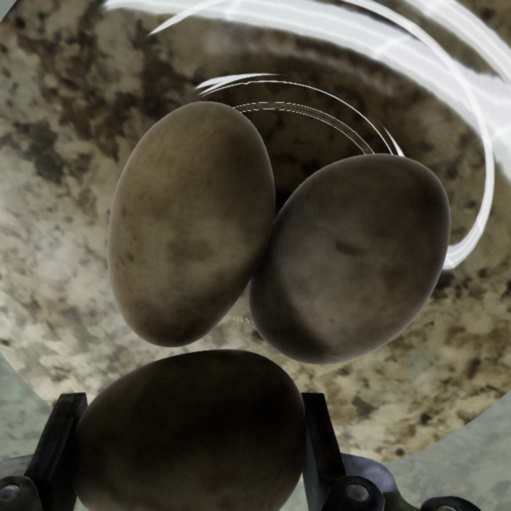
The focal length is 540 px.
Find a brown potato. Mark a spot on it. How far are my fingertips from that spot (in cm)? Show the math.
Where the fingertips would meet: at (193, 406), depth ≈ 17.6 cm
Brown potato: at (370, 256), depth ≈ 14.0 cm
Ahead = object depth − fingertip depth = 14.0 − 17.6 = -3.6 cm
Right of the fingertips ≈ 4.7 cm
Down from the fingertips ≈ -4.9 cm
Straight-line distance = √(ahead² + right² + down²) = √((-3.6)² + 4.7² + (-4.9)²) = 7.7 cm
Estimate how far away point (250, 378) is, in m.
0.146
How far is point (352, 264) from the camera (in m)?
0.141
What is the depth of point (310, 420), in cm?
15.1
